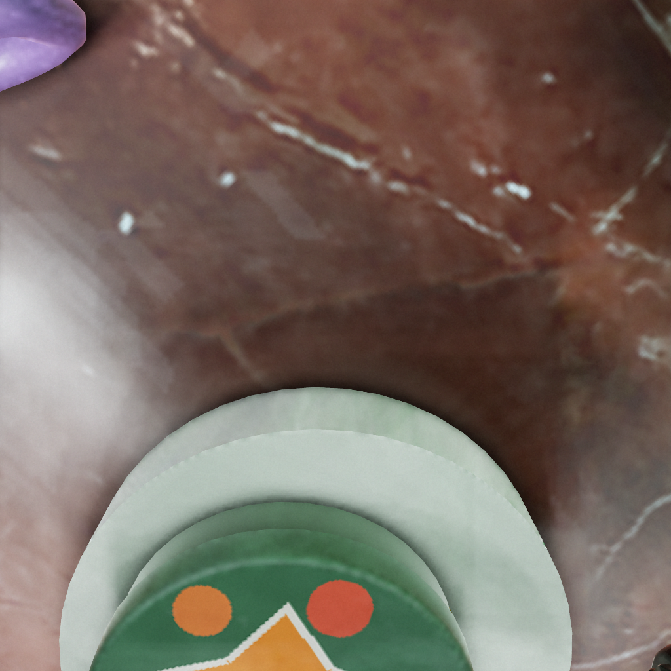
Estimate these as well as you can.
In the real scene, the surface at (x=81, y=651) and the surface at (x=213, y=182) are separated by 6.7 centimeters, point to point.
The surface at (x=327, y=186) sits 10.2 centimeters from the camera.
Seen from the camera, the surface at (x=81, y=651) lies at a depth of 10.5 centimeters.
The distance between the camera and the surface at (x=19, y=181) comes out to 10.1 centimeters.
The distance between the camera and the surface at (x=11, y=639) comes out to 12.2 centimeters.
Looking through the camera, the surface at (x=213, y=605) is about 8.4 centimeters away.
